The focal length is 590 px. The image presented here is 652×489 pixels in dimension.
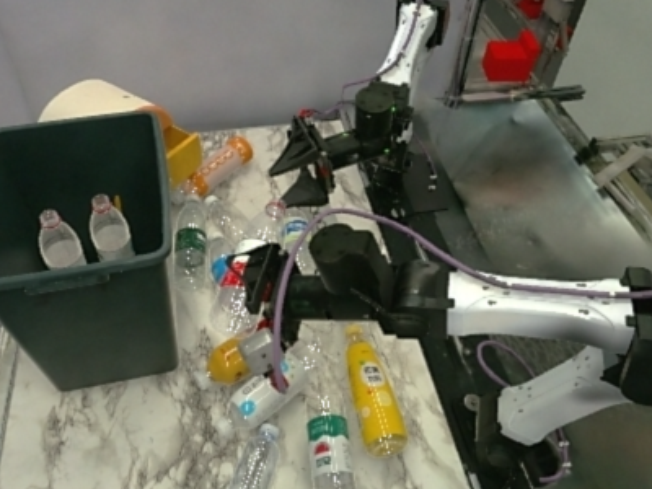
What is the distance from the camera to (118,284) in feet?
2.565

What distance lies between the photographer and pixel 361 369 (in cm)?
98.7

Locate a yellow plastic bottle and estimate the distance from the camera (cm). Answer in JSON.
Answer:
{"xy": [372, 393], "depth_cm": 95.3}

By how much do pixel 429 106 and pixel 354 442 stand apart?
2.975 feet

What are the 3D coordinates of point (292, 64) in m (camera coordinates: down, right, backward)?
(-0.437, -0.081, -1.404)

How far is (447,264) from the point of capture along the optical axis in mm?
688

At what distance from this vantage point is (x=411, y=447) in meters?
0.972

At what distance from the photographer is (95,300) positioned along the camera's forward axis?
797 mm

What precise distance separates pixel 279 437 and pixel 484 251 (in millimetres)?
561

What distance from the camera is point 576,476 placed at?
0.960 m

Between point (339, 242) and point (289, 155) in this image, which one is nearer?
point (339, 242)

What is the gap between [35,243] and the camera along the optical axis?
1008 mm

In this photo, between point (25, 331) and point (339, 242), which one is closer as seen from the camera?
point (339, 242)

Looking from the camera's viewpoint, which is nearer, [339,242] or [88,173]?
[339,242]

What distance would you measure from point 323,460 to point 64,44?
997mm

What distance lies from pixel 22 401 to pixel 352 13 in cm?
103.9

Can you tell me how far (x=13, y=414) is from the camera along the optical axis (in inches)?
37.81

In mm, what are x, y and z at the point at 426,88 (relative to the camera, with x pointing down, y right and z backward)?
(-412, 264, -1557)
